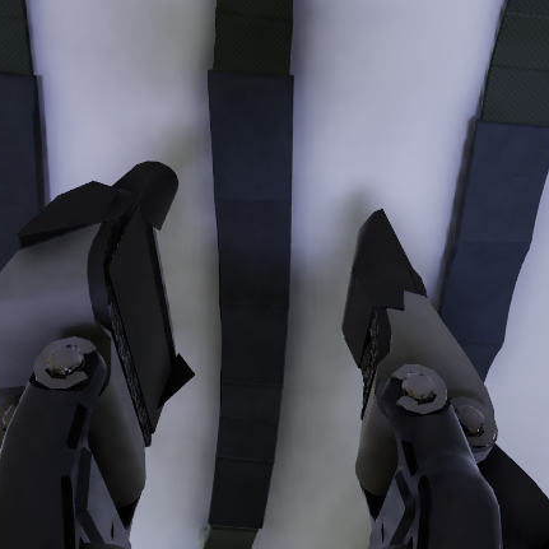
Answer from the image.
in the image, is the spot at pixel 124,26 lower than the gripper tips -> no
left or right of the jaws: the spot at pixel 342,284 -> right
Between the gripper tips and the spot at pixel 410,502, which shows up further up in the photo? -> the gripper tips
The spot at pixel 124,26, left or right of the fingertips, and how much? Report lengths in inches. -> left: 1.4 in
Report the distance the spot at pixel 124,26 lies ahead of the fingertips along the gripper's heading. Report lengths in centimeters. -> 3.8 cm
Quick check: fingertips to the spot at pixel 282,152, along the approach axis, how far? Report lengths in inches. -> 0.8 in
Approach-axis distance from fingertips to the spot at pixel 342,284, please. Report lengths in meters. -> 0.017 m
